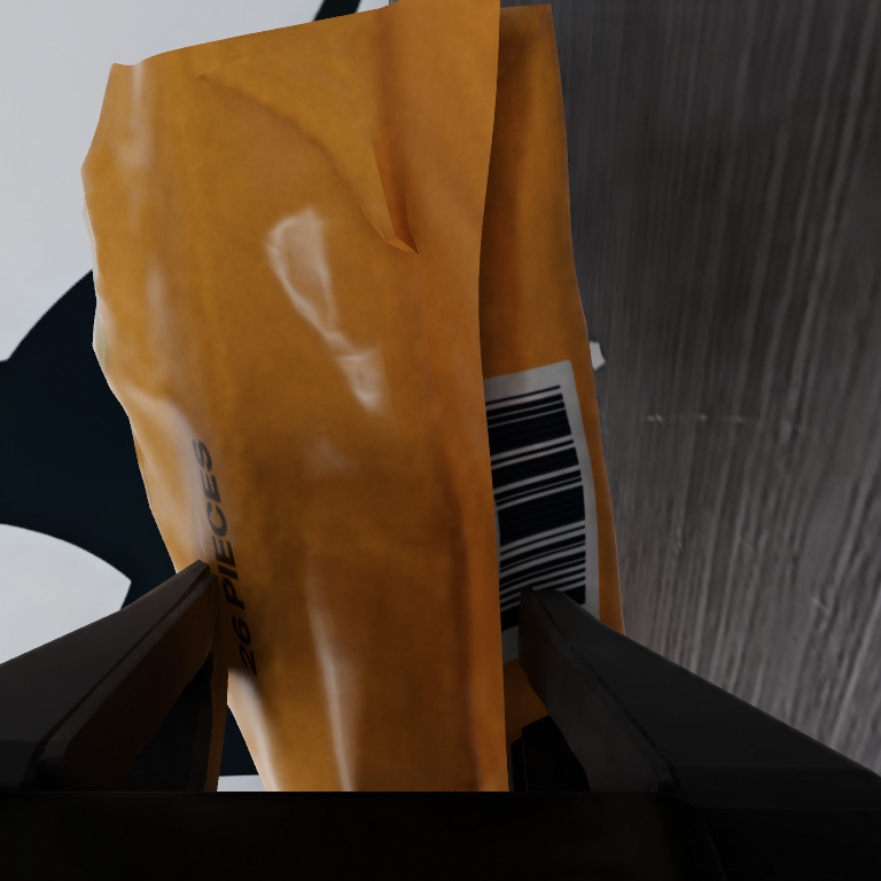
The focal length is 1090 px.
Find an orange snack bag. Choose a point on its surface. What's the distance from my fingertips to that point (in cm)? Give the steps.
Where the fingertips would meet: at (365, 606), depth ≈ 16.2 cm
Orange snack bag: at (248, 243), depth ≈ 12.5 cm
Ahead = object depth - fingertip depth = 12.5 - 16.2 = -3.7 cm
Right of the fingertips ≈ -1.3 cm
Down from the fingertips ≈ -4.7 cm
Total distance = √(ahead² + right² + down²) = √((-3.7)² + (-1.3)² + (-4.7)²) = 6.1 cm
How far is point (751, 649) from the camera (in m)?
0.26
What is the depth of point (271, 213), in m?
0.12
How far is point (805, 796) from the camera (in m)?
0.09
